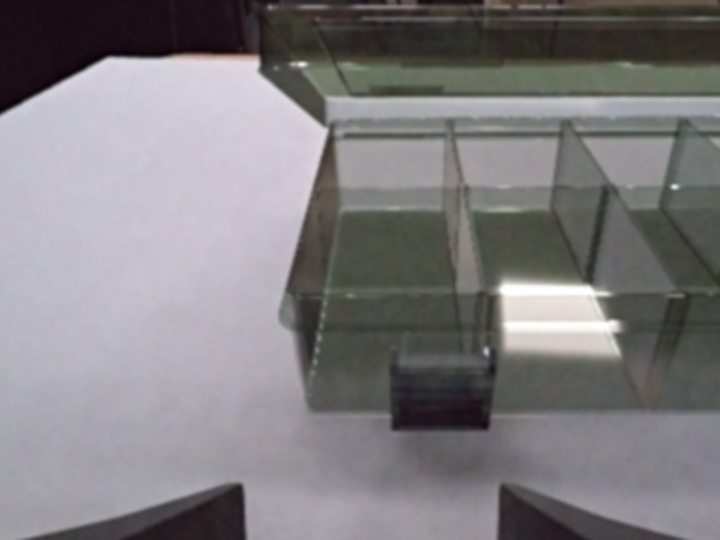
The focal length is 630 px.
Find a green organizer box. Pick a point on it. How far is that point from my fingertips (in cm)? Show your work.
Where the fingertips would meet: at (371, 518), depth ≈ 10.9 cm
Green organizer box: at (578, 283), depth ≈ 22.4 cm
Ahead = object depth − fingertip depth = 22.4 − 10.9 = 11.5 cm
Right of the fingertips ≈ 6.9 cm
Down from the fingertips ≈ -4.0 cm
Straight-line distance = √(ahead² + right² + down²) = √(11.5² + 6.9² + (-4.0)²) = 14.0 cm
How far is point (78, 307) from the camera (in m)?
0.220
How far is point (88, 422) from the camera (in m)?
0.174
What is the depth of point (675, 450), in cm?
16.5
